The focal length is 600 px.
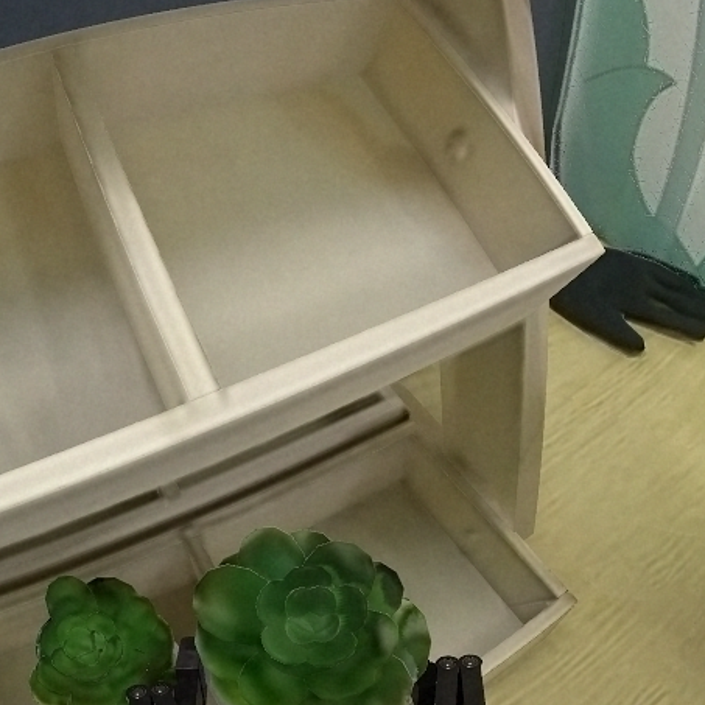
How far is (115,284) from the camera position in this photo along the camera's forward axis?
16.8cm

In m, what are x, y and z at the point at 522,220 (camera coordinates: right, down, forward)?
(0.059, -0.044, 0.199)

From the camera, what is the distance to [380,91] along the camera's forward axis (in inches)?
9.22

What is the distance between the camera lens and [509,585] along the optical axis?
0.926 ft

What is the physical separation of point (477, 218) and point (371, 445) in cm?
14.1

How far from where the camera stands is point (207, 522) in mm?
272

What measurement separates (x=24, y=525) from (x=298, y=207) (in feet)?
0.442

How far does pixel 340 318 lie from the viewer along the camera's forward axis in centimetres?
19.2

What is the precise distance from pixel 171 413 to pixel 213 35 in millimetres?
133

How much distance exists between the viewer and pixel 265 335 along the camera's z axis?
0.182 meters

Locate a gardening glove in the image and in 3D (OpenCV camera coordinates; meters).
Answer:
(673,313), at (0.273, -0.029, 0.462)

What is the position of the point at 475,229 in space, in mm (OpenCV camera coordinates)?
(47, -46, 221)

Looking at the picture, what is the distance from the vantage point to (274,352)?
18.1cm

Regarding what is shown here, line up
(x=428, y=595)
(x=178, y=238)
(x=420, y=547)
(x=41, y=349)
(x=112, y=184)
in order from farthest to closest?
(x=420, y=547) > (x=428, y=595) > (x=178, y=238) > (x=41, y=349) > (x=112, y=184)

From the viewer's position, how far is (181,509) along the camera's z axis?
272 millimetres

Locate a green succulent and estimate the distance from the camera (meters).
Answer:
[290,657], 0.134 meters

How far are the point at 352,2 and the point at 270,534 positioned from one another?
7.32 inches

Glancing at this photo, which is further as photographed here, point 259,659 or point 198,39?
point 198,39

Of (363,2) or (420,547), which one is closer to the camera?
(363,2)
